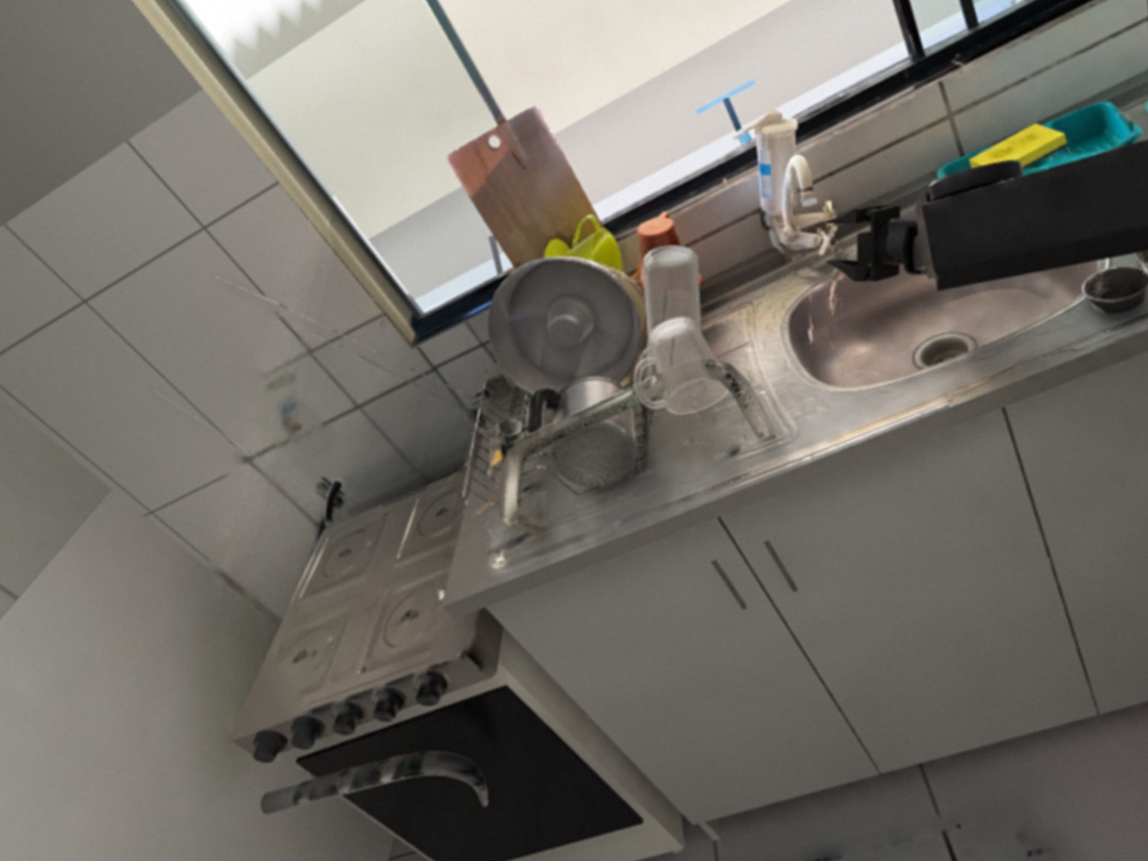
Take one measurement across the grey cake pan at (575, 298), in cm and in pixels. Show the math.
Real size ~ 23.6 cm
Edges: (488, 334), (637, 312)
Size in pixels = sqrt((637 - 488)**2 + (334 - 312)**2) = 151 px
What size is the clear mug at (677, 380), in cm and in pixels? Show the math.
Real size ~ 11.4 cm
Edges: (653, 330), (693, 411)
Size in pixels = sqrt((693 - 653)**2 + (411 - 330)**2) = 90 px
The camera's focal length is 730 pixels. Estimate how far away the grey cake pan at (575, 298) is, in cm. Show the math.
Distance from the camera = focal length * real size / size in pixels = 730 * 23.6 / 151 = 114.1 cm
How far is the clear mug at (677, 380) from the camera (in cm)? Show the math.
Distance from the camera = focal length * real size / size in pixels = 730 * 11.4 / 90 = 92.5 cm
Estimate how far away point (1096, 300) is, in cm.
84.0
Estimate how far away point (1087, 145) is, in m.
1.126
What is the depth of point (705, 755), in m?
1.302
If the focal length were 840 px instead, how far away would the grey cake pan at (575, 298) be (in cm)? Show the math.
Distance from the camera = focal length * real size / size in pixels = 840 * 23.6 / 151 = 131.3 cm
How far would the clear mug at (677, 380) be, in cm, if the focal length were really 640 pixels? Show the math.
Distance from the camera = focal length * real size / size in pixels = 640 * 11.4 / 90 = 81.1 cm
